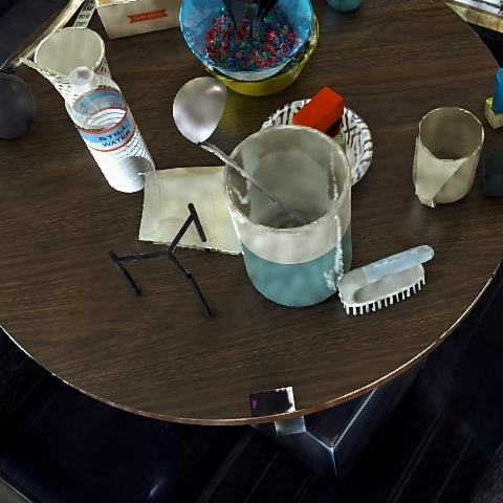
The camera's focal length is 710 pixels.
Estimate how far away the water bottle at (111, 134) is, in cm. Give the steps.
Physical size: about 6.2 cm
Edge pixels: (88, 146), (135, 122)
Apparent size = sqrt((135 - 88)^2 + (146 - 122)^2) = 53 px
Depth = focal length * physical size / apparent size = 710 * 6.2 / 53 = 83.1 cm
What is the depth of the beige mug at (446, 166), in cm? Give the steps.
Physical size: about 12.2 cm
Edge pixels: (442, 203), (454, 107)
Apparent size = sqrt((454 - 442)^2 + (203 - 107)^2) = 97 px
Depth = focal length * physical size / apparent size = 710 * 12.2 / 97 = 89.3 cm
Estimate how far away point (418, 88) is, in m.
0.998
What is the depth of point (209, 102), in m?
0.659
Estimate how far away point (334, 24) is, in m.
1.057
